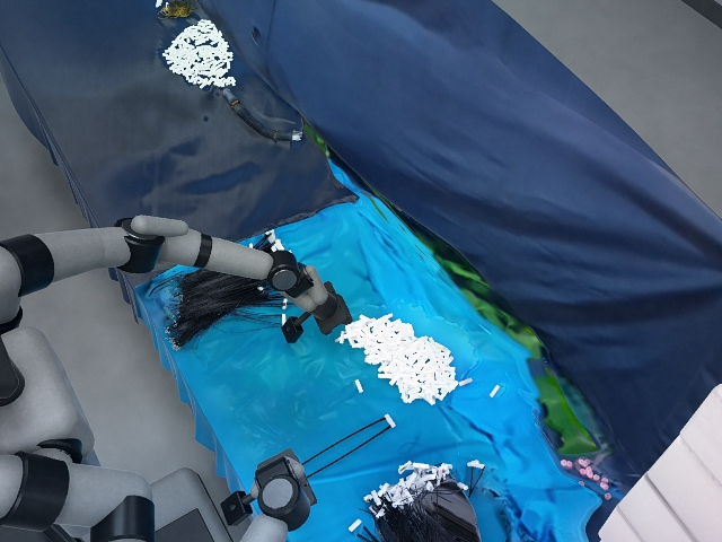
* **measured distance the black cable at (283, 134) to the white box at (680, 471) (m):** 1.3
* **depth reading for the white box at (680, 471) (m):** 1.0
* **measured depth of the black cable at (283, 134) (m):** 2.0
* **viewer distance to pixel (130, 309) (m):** 2.6
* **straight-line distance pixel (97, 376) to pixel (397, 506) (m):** 1.4
